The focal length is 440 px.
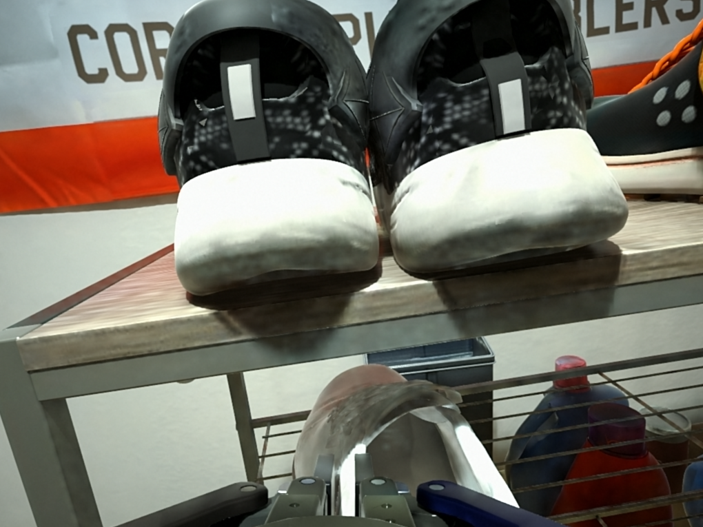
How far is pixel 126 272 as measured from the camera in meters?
0.245

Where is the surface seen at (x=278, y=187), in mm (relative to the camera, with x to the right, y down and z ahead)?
(-23, -24, 136)

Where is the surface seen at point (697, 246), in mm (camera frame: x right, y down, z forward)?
(127, -6, 159)

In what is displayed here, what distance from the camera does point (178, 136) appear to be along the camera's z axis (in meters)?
0.149

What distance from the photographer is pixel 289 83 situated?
5.75 inches

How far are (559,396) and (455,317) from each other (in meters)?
0.692

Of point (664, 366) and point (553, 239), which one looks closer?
point (553, 239)

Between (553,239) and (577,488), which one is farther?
(577,488)

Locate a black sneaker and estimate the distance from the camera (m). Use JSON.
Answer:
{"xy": [263, 122], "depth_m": 0.138}

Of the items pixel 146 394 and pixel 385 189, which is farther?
pixel 146 394

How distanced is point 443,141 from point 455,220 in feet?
0.092

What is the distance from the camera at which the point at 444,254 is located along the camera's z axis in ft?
0.472

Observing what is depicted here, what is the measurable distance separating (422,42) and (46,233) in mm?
838

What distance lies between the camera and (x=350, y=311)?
0.504 ft

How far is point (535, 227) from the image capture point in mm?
127

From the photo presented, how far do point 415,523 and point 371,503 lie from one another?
0.026 meters

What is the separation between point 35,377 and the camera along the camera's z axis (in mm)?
150

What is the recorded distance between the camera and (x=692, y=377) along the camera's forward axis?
0.950 meters
